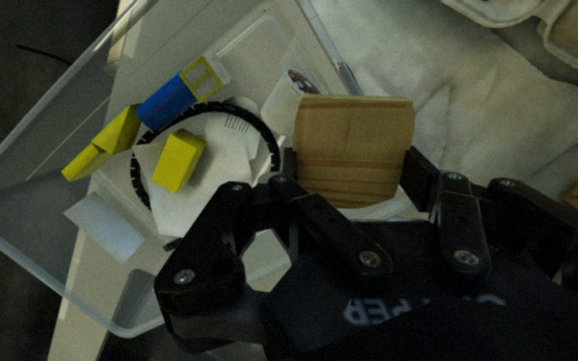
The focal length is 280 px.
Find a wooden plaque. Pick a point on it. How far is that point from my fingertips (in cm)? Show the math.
Where the fingertips would meet: pixel (345, 159), depth ≈ 17.0 cm
Wooden plaque: pixel (358, 138), depth ≈ 14.9 cm
Forward = object depth − fingertip depth = 14.9 − 17.0 = -2.1 cm
Right of the fingertips ≈ 0.3 cm
Down from the fingertips ≈ -0.9 cm
Distance = √(forward² + right² + down²) = √((-2.1)² + 0.3² + (-0.9)²) = 2.3 cm
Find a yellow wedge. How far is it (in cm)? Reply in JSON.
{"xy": [127, 127], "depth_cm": 28.0}
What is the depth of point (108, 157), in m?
0.314
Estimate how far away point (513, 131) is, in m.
0.273
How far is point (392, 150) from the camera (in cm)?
15.3
